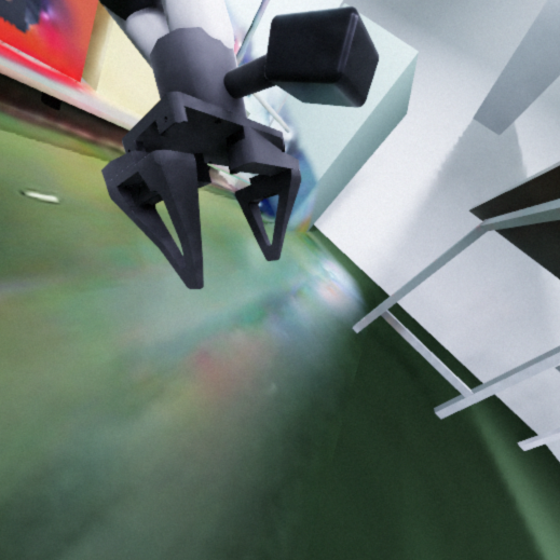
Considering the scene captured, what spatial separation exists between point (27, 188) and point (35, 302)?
39.4 centimetres

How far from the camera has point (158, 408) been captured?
0.407 m

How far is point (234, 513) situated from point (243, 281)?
702mm

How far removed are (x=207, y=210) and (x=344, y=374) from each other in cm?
106.0

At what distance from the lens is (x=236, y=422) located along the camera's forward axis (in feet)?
1.595

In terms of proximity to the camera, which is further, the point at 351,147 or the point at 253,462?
the point at 351,147

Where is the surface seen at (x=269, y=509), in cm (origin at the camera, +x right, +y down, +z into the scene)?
(-2.3, 42.7, 40.5)

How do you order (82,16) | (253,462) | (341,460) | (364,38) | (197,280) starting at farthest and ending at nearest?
1. (82,16)
2. (341,460)
3. (253,462)
4. (197,280)
5. (364,38)

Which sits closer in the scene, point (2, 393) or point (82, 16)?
point (2, 393)

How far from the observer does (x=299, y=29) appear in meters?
0.102

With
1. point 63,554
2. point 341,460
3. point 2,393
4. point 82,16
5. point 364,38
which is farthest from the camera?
point 82,16

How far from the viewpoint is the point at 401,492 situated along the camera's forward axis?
65.4 cm

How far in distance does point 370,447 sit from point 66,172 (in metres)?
1.314

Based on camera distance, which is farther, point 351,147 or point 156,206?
point 351,147

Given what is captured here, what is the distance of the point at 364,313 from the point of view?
5.761ft

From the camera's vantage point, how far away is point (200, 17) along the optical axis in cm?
13.3

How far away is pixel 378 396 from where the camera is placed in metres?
0.972

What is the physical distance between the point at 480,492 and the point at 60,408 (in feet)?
4.814

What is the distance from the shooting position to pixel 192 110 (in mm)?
121

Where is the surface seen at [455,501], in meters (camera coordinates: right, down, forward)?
(0.601, 0.770, 0.790)

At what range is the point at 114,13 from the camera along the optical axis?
0.140 metres

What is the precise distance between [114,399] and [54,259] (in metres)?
0.351

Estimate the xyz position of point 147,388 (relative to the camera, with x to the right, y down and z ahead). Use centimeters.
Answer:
(-25.8, 21.2, 41.9)
